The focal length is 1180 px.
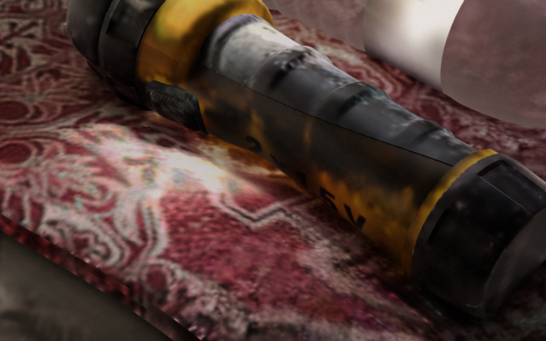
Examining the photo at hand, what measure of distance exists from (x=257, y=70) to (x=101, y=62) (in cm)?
6.7

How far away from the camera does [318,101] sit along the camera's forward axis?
0.397 metres

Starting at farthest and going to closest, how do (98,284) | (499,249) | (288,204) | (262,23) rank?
(262,23)
(288,204)
(98,284)
(499,249)

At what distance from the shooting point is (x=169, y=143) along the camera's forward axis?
430 mm

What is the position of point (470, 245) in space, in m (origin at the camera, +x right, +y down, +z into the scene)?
(0.059, 0.023, 0.355)

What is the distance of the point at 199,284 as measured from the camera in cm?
36.3

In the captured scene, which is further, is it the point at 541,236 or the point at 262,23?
the point at 262,23

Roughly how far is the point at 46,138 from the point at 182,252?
0.293 feet

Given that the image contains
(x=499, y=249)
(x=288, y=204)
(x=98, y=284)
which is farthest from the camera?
(x=288, y=204)

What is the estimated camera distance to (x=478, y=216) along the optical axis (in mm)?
354

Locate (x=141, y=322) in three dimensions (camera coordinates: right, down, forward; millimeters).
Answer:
(-42, 48, 376)

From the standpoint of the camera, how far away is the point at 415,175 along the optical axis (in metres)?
0.371

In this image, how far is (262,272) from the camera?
14.46 inches

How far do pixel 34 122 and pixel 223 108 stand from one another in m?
0.077

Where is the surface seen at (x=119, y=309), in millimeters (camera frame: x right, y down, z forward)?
(-50, 45, 381)

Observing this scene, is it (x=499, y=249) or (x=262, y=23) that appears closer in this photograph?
(x=499, y=249)

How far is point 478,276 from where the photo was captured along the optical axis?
354 millimetres

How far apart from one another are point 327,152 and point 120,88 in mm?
101

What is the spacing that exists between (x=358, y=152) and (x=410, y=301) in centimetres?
5.1

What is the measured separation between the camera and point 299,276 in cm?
36.8

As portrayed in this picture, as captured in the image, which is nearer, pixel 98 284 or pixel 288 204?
pixel 98 284

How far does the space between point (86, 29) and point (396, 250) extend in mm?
149

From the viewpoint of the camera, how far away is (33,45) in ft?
1.587
